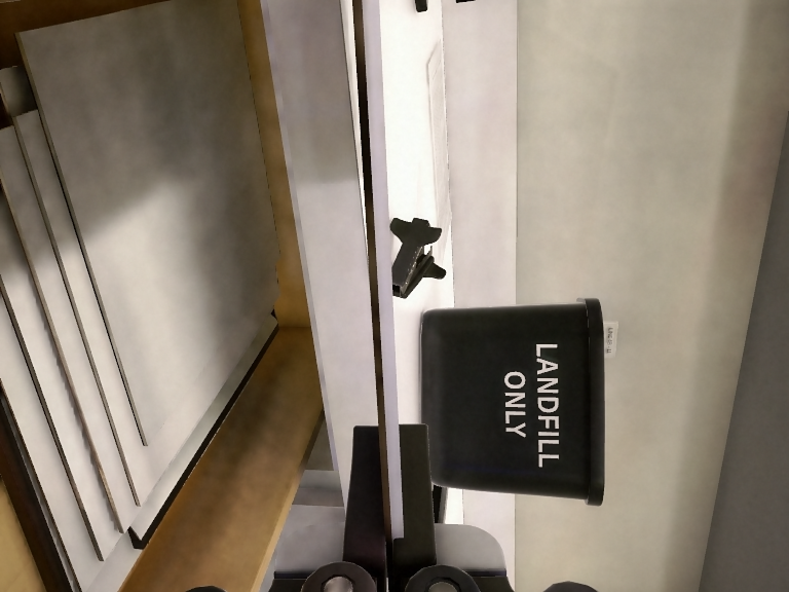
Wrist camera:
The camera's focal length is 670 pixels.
How far ahead of your fingertips is the black staple remover at 408,267, counting only the way the gripper faces? A rough figure will do. Tell me briefly.
31 cm ahead.
Hey, is the hand aimed at the black staple remover at 408,267 to within about 4 cm? Answer yes or no.
no
